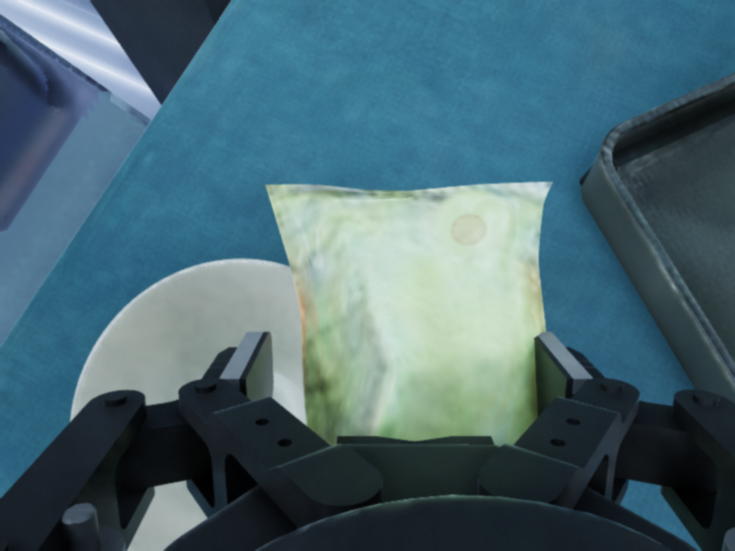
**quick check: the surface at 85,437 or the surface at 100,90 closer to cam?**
surface at 85,437

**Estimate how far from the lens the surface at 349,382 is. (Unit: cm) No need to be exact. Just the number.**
16

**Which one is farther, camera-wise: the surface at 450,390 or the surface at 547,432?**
surface at 450,390

